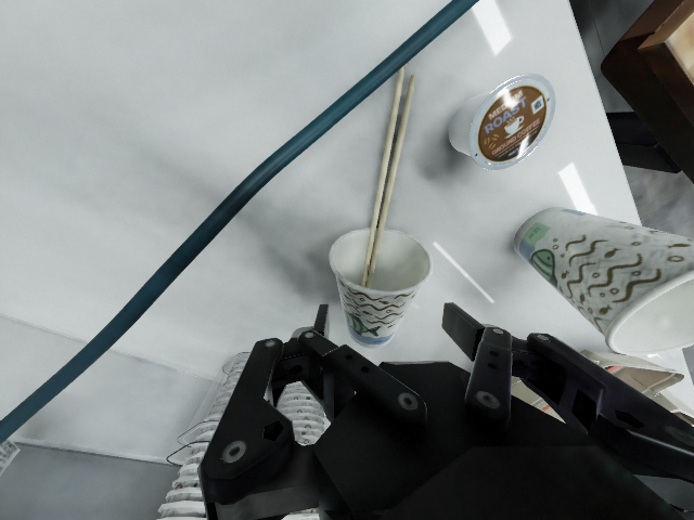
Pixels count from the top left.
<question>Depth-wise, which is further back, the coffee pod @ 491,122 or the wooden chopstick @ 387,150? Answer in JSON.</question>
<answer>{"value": "wooden chopstick"}</answer>
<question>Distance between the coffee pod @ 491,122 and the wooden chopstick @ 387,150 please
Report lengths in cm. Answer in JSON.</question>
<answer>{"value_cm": 7.0}</answer>
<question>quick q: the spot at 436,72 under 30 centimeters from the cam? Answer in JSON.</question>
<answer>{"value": true}</answer>
